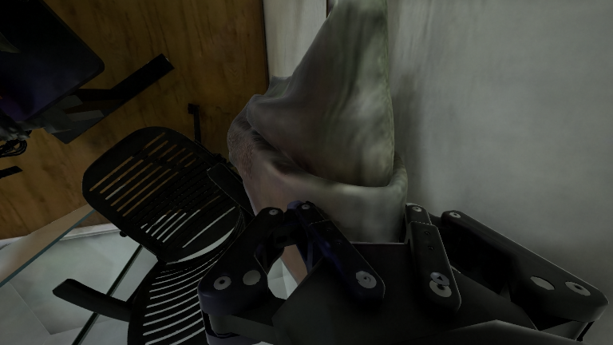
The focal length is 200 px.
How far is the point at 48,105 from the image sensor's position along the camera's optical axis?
0.394 metres

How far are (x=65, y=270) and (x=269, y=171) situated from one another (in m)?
1.839

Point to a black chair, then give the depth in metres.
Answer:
[190,188], 0.802 metres

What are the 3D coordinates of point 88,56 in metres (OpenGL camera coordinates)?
(-0.411, 0.220, -0.384)

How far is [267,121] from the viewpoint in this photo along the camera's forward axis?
0.644ft

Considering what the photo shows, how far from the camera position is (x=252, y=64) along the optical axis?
3.630 feet

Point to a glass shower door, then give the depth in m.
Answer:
[15, 255], 0.766 m

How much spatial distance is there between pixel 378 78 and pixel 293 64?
501 millimetres

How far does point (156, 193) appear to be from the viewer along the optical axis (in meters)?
0.771

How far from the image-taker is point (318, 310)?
0.064m

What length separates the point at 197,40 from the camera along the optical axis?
1005 millimetres

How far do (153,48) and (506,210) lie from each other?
1347 mm

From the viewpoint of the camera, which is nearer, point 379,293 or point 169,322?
point 379,293

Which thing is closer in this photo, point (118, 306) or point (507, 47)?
point (507, 47)

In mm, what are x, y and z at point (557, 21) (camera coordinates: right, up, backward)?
(112, 67, -91)

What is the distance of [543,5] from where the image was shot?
0.310ft

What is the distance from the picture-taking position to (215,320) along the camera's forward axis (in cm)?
6.9

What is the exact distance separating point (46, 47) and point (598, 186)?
69.1cm

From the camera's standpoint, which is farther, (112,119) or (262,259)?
(112,119)
